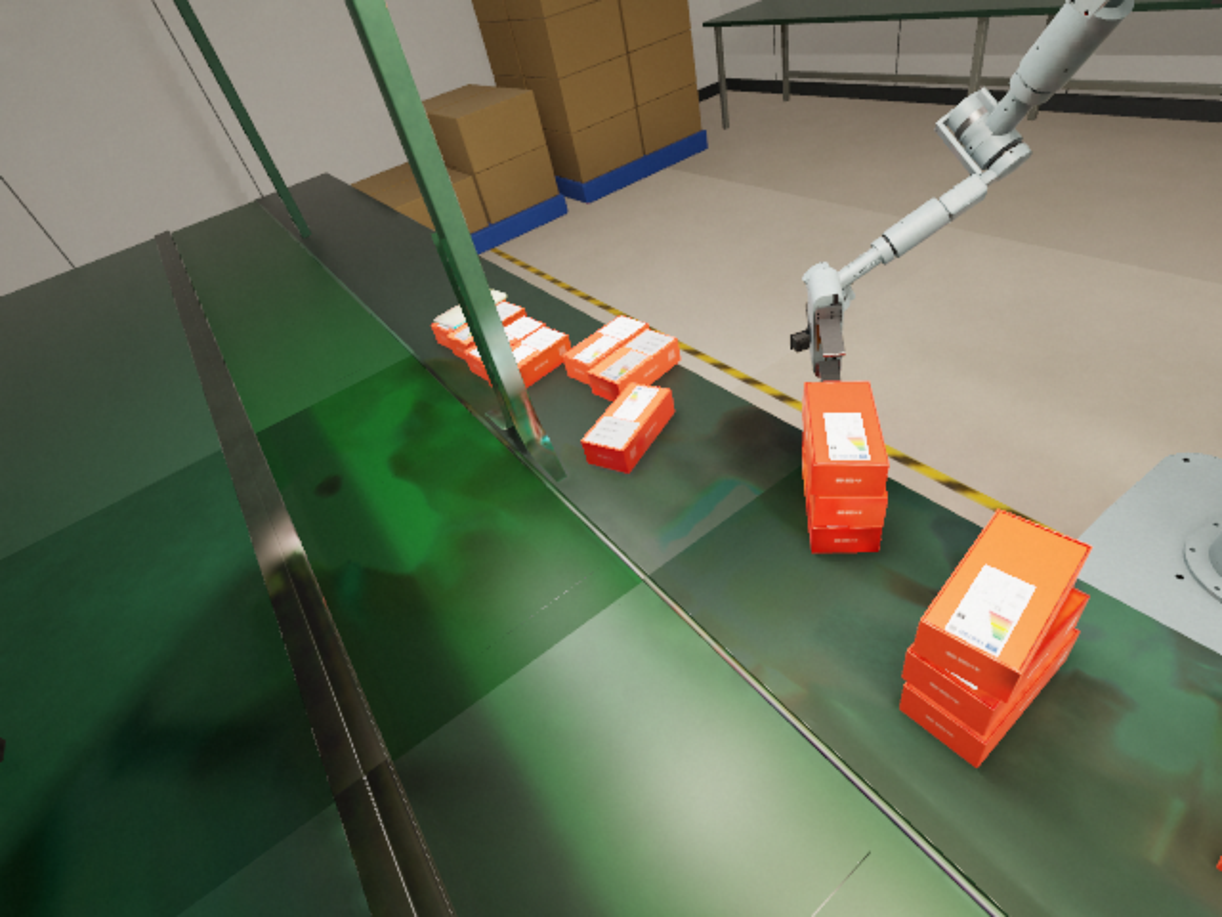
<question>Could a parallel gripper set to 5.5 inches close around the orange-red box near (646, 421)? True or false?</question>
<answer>True.</answer>
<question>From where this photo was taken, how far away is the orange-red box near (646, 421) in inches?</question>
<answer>44.3 inches.</answer>
